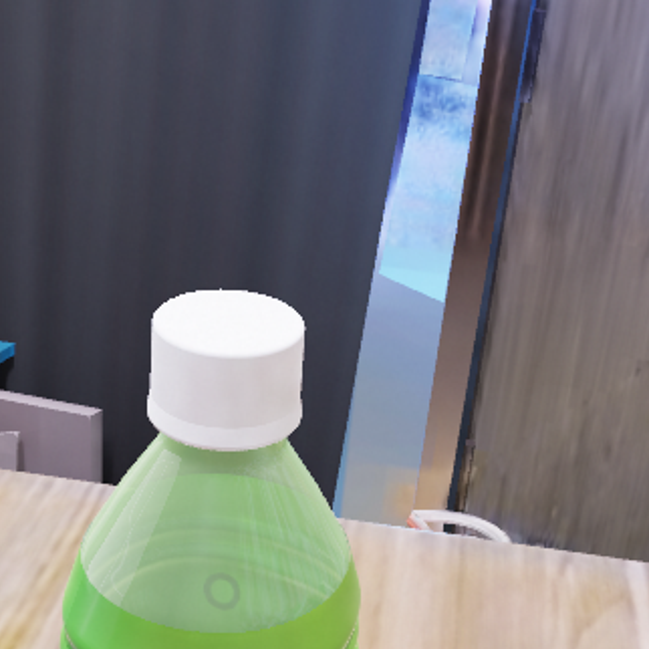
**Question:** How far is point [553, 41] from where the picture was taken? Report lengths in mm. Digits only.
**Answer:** 1605

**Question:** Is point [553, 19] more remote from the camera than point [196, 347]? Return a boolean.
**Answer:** True

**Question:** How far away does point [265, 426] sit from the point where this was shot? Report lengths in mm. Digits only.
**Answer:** 232

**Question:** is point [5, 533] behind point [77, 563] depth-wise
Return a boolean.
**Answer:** True

